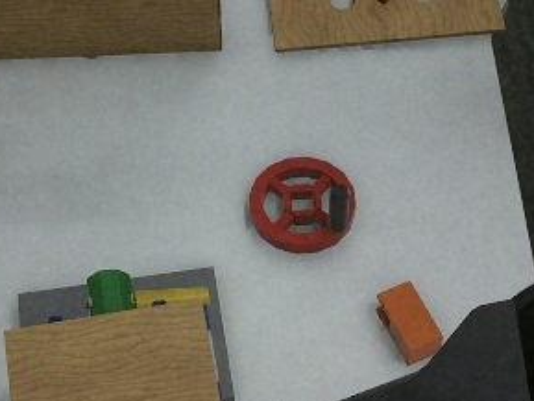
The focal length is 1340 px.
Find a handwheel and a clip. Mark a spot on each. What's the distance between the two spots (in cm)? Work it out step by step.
Handwheel: pixel (331, 178), depth ≈ 92.4 cm
Clip: pixel (394, 315), depth ≈ 85.9 cm
Gap across the image ≈ 10.2 cm
Depth gap = 92.4 - 85.9 = 6.5 cm
Straight-line distance = √(gap across the image² + depth gap²) = √(10.2² + 6.5²) = 12.1 cm
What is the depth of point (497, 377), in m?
0.438
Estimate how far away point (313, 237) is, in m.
0.900
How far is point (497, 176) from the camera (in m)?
0.938
